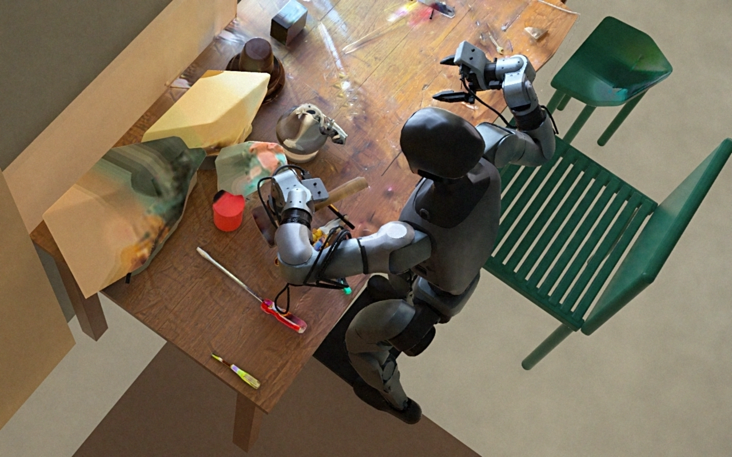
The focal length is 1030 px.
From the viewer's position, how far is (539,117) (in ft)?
6.747

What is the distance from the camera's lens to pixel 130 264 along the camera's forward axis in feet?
6.752

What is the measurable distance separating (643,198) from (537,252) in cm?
34.3

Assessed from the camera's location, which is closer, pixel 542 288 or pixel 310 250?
pixel 310 250

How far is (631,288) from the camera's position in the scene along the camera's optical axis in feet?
7.319

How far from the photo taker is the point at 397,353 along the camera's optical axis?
9.413 feet

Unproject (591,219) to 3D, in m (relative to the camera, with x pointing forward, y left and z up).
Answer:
(2.636, -0.579, 0.024)

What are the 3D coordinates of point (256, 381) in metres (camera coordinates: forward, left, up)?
(2.039, 0.218, -0.304)

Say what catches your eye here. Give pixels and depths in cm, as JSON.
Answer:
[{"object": "green stool", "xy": [595, 69], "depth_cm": 280.9}, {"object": "green chair", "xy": [657, 252], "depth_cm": 219.4}, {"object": "box", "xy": [287, 20], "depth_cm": 230.9}, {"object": "yellow container", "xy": [217, 109], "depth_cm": 209.0}, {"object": "brown sledge hammer", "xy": [350, 187], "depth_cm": 214.2}]

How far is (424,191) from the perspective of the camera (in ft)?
6.163

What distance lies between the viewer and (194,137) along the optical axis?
2.086 m

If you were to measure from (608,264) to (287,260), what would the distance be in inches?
42.53

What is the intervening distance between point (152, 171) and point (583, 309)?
1.124 meters

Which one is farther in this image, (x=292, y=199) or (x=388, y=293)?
(x=388, y=293)

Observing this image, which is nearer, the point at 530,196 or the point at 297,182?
the point at 297,182

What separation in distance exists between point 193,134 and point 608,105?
124.6 centimetres

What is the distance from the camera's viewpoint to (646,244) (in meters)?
2.401

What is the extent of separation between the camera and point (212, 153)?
2164 millimetres
